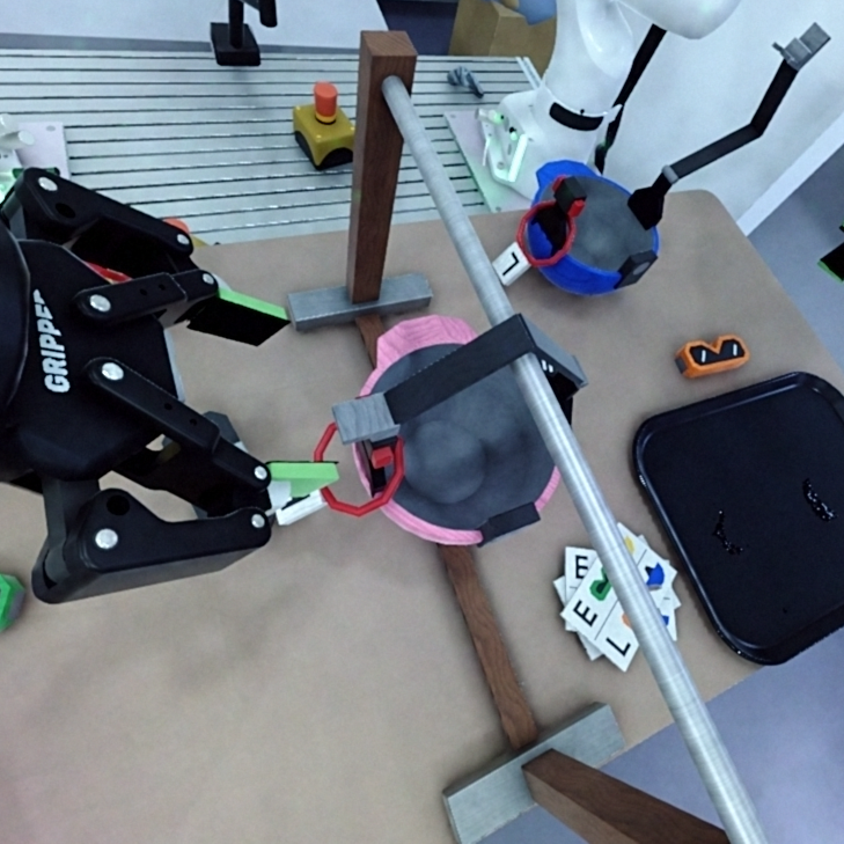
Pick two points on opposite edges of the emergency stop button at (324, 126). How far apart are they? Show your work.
Physical size: about 9.3 cm
Edge pixels: (295, 140), (347, 116)
Apparent size = sqrt((347 - 295)^2 + (140 - 116)^2) = 57 px
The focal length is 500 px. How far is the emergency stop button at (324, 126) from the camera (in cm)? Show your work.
Distance from the camera = focal length * physical size / apparent size = 500 * 9.3 / 57 = 81.6 cm
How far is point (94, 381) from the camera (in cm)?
14.6
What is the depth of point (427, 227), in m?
0.632
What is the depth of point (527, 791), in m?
0.384
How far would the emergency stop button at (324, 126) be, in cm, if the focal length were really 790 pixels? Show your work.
Distance from the camera = focal length * physical size / apparent size = 790 * 9.3 / 57 = 128.9 cm
